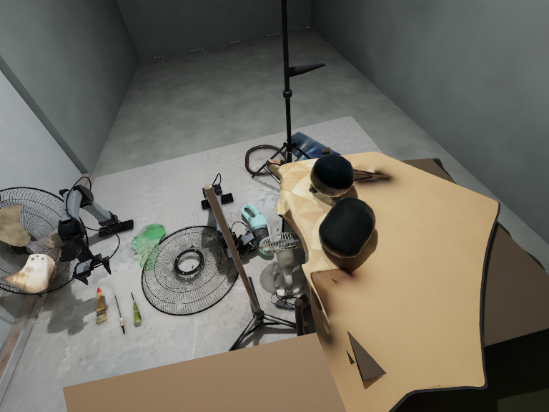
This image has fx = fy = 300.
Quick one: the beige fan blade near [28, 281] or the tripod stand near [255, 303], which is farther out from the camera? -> The beige fan blade
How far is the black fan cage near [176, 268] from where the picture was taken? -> 1.53 metres
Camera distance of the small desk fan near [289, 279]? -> 1.38 metres
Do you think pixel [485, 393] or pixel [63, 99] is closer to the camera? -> Pixel [485, 393]
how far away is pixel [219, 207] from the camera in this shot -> 0.72 metres
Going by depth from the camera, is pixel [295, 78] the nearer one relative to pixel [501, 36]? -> No
